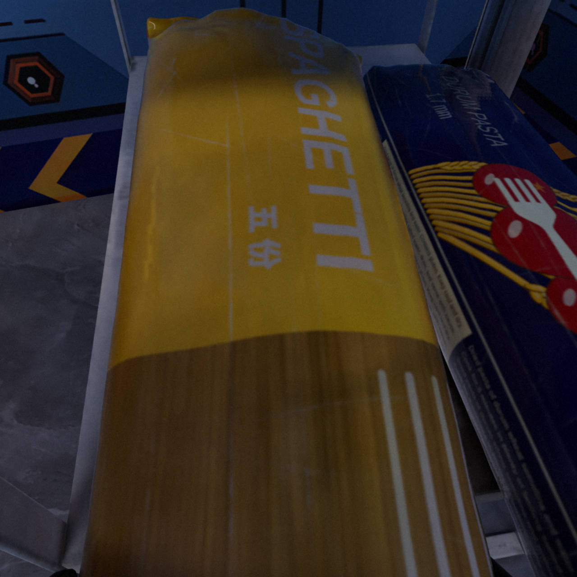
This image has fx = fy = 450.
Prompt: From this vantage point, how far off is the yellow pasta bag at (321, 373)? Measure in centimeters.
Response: approx. 8.7 cm

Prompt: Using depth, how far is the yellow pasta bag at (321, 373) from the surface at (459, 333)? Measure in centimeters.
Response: approx. 6.1 cm

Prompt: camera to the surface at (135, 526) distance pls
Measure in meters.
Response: approx. 0.079 m

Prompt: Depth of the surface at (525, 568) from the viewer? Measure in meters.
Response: approx. 0.256 m

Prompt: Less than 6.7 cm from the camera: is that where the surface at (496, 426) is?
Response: no

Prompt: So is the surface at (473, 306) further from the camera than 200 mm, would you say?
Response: no

